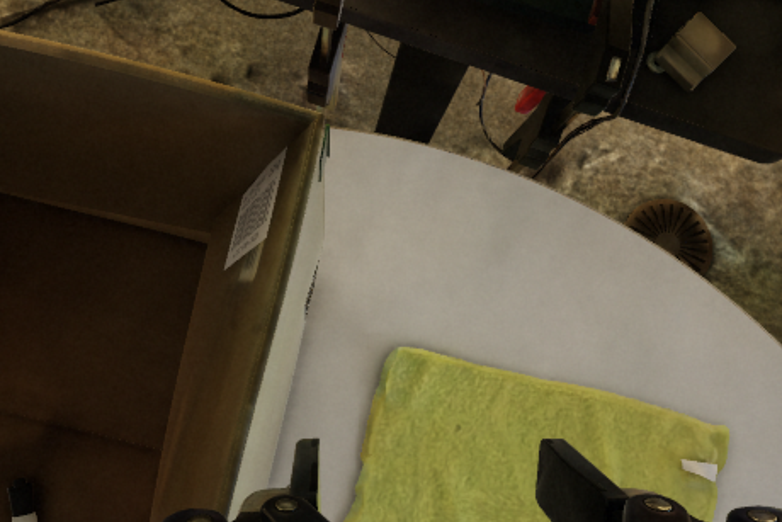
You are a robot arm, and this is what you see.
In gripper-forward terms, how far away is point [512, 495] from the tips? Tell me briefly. Still 25.4 cm.
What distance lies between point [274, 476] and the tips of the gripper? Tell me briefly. My estimate: 29.8 cm.
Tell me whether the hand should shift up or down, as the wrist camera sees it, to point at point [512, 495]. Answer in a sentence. It has to go down to point at point [512, 495].
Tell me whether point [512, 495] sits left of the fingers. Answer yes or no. No.
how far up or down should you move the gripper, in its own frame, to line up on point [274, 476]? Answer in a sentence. The gripper's vertical error to point [274, 476], expressed in its own frame, is 13.5 cm down.
